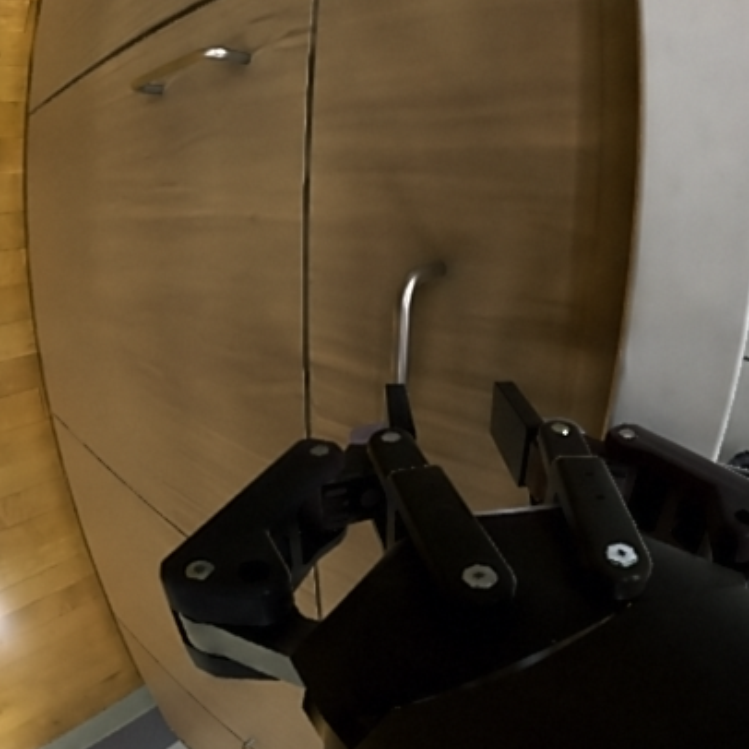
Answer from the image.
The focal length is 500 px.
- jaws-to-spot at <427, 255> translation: left by 0.001 m; up by 0.047 m; forward by 0.049 m
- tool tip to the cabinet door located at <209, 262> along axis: 0.147 m
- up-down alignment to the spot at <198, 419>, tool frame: down by 0.083 m
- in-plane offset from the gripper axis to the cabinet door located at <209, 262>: left by 0.125 m; up by 0.033 m
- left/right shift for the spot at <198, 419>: left by 0.152 m
